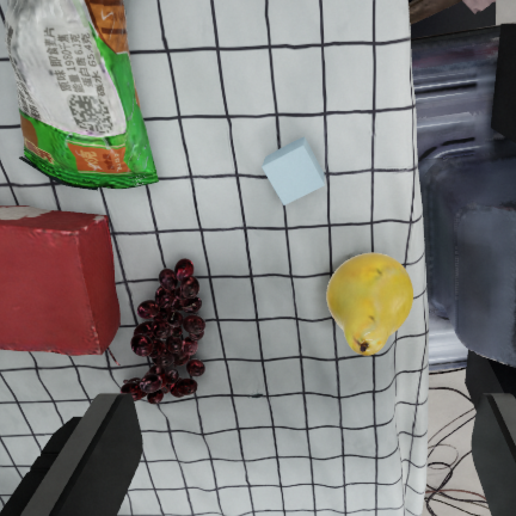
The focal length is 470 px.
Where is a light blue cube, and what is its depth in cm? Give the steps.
Pixel: (287, 167)
Opposite edges: (281, 148), (304, 194)
Span in pixels = sqrt((304 - 281)^2 + (194 - 148)^2) = 51 px
Physical span: about 4.1 cm
Distance from the camera = focal length * physical span / span in pixels = 470 * 4.1 / 51 = 37.8 cm
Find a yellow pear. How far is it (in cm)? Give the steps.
Pixel: (386, 295)
Opposite edges: (340, 327), (402, 265)
Span in pixels = sqrt((402 - 340)^2 + (327 - 265)^2) = 88 px
Physical span: about 7.3 cm
Distance from the camera = focal length * physical span / span in pixels = 470 * 7.3 / 88 = 39.0 cm
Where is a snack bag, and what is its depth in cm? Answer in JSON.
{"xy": [78, 40], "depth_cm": 29.6}
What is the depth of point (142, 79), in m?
0.354
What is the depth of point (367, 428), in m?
0.514
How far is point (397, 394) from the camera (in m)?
0.534
